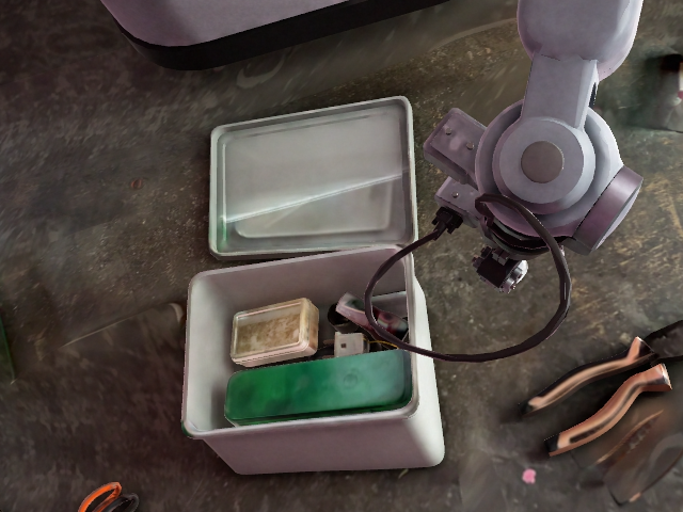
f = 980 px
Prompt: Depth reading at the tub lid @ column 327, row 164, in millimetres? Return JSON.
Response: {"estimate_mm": 1197}

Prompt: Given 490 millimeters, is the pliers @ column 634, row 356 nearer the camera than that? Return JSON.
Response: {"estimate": false}

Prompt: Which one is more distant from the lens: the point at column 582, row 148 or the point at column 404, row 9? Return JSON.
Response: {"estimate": "point at column 404, row 9"}

